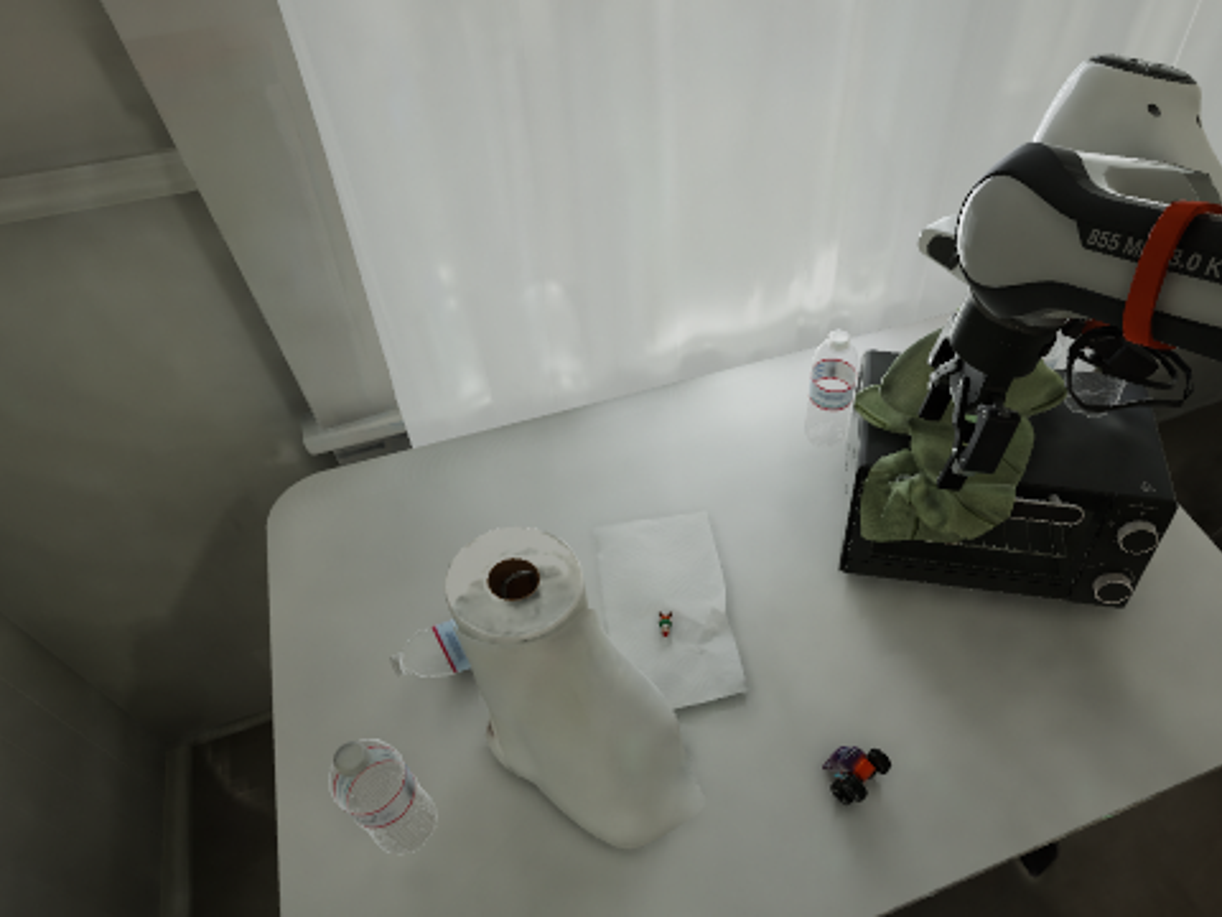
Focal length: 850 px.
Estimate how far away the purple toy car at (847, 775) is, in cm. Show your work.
Actual span ≈ 6.7 cm
Edges: (832, 792), (875, 748)
Apparent span = √((875 - 832)² + (792 - 748)²) = 62 px
Depth = focal length × actual span / apparent span = 850 × 6.7 / 62 = 91.9 cm
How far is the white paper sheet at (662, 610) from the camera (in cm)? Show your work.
Actual span ≈ 14.8 cm
Edges: (608, 623), (725, 597)
Apparent span = √((725 - 608)² + (623 - 597)²) = 120 px
Depth = focal length × actual span / apparent span = 850 × 14.8 / 120 = 104.8 cm
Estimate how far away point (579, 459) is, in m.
1.23
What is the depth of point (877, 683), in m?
1.01
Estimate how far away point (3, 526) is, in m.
1.18
